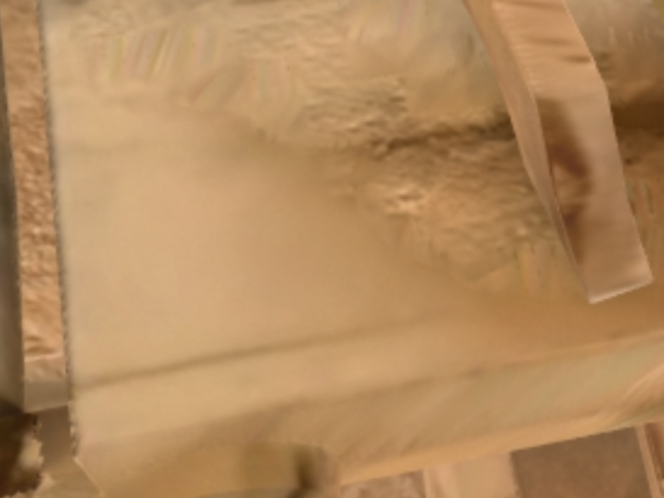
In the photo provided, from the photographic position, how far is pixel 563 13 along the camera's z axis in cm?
33.5

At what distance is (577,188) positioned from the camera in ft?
1.09

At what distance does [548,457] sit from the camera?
2.948ft

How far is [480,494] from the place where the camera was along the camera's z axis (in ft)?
1.80

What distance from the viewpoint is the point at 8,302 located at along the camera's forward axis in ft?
1.23

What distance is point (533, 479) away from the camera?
2.924 ft

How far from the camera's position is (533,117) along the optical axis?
33.2cm

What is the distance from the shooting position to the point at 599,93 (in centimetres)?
32.5

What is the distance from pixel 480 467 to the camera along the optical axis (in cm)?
55.5
